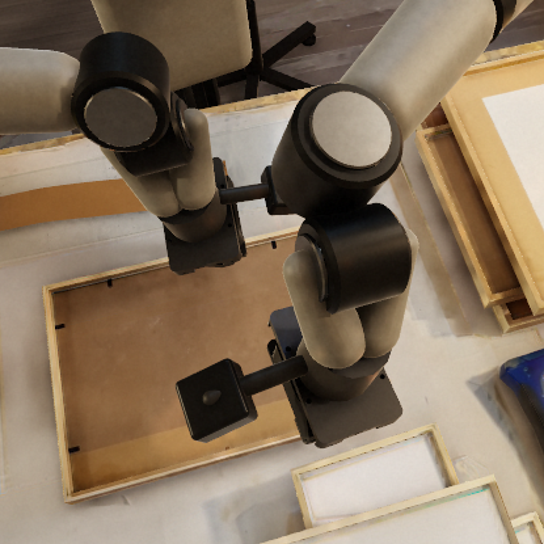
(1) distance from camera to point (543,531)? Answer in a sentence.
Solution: I'd estimate 22.4 in.
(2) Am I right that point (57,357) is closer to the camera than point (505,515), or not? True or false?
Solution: false
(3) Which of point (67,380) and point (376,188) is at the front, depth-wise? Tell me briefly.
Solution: Looks like point (376,188).
